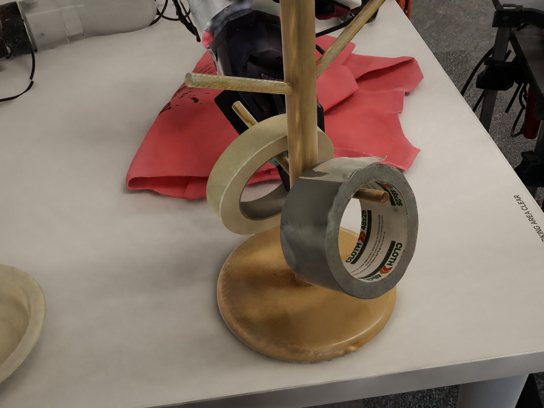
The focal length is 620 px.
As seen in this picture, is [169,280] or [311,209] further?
[169,280]

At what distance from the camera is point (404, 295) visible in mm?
569

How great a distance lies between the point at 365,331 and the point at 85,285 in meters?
0.272

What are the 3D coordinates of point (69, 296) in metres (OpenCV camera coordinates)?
(-0.193, 0.088, 0.593)

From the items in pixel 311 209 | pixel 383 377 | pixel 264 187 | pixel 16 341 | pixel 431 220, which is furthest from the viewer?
pixel 264 187

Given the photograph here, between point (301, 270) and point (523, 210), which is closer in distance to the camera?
point (301, 270)

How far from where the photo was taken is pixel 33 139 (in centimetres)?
80.3

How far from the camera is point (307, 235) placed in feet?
1.451

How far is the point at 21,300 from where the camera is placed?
21.99 inches

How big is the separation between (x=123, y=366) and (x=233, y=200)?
17.1 centimetres

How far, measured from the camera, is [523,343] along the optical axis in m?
0.521

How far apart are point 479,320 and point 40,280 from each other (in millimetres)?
415

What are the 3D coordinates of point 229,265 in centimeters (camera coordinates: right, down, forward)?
(-4.0, 5.9, 59.2)

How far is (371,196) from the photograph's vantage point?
43.4 cm

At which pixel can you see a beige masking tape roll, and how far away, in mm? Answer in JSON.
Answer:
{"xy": [221, 196], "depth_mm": 495}

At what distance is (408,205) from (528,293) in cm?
17.1

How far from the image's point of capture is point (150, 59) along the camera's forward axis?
0.953 m

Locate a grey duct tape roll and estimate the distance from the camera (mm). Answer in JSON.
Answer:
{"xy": [311, 230], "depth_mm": 440}

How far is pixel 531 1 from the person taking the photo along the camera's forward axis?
0.986m
